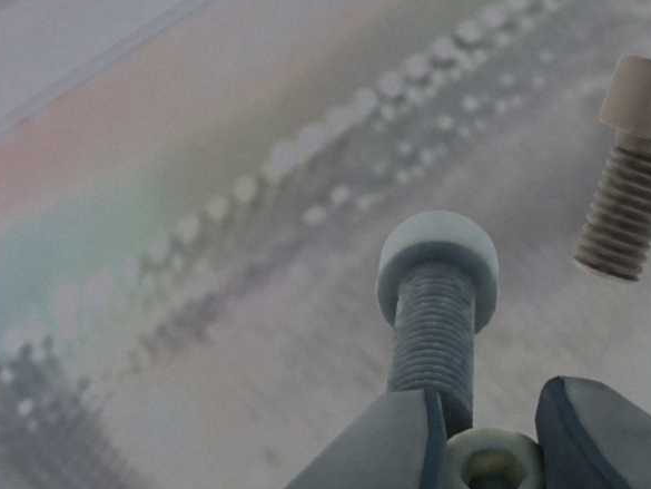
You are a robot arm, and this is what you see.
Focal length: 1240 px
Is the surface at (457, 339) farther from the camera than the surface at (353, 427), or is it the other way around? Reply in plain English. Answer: Seen from the camera, of the surface at (457, 339) and the surface at (353, 427) the further one is the surface at (457, 339).
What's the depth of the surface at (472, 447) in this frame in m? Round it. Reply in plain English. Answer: In camera coordinates, the surface at (472, 447) has a depth of 0.10 meters.
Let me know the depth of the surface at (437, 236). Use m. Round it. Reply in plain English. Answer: From the look of it, the surface at (437, 236) is 0.13 meters from the camera.
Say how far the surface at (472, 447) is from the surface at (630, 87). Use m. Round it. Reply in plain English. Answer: The segment joining the surface at (472, 447) and the surface at (630, 87) has a length of 0.05 meters.
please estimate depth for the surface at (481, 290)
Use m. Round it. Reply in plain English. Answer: In this image, the depth of the surface at (481, 290) is roughly 0.13 meters.
